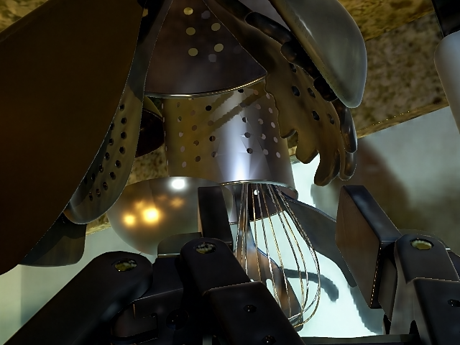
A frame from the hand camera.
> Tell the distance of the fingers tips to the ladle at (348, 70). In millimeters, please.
60 millimetres
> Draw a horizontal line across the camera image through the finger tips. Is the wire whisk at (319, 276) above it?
no
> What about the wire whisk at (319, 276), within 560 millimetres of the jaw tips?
yes
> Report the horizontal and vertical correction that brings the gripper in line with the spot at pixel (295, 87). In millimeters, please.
28 millimetres right, then 14 millimetres up
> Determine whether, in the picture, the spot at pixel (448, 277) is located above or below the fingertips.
below
